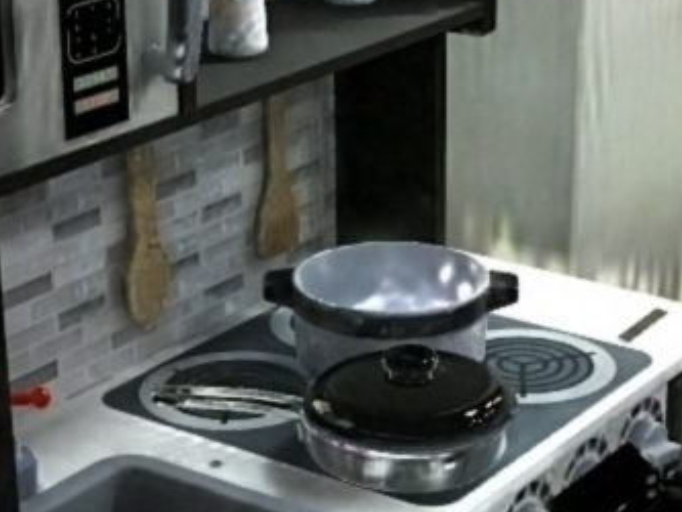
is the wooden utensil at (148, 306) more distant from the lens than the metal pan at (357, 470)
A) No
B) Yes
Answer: B)
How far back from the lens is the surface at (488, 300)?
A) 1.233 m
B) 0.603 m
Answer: A)
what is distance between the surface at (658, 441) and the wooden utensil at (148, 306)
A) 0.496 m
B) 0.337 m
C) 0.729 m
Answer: B)
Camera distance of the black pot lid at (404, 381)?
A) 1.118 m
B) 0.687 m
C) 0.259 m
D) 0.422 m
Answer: A)
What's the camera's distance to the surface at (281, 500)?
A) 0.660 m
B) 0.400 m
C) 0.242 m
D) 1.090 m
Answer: D)
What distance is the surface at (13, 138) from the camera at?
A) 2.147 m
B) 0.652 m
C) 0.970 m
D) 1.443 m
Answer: C)
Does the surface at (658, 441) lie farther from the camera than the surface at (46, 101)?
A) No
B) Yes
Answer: B)
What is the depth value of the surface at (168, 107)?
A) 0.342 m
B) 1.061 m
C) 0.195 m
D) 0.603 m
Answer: B)
